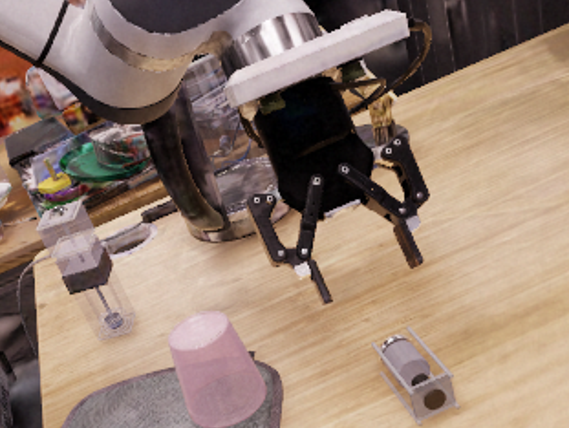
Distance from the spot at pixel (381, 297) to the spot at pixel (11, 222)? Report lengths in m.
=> Approx. 0.954 meters
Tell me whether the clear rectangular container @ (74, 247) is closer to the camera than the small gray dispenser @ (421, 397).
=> Nope
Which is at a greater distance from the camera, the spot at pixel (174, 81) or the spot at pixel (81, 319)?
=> The spot at pixel (81, 319)
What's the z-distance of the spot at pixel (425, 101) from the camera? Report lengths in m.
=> Approx. 1.151 meters
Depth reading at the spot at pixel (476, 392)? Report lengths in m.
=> Approx. 0.580 meters
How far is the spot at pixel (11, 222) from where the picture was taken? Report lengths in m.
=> Approx. 1.442 meters
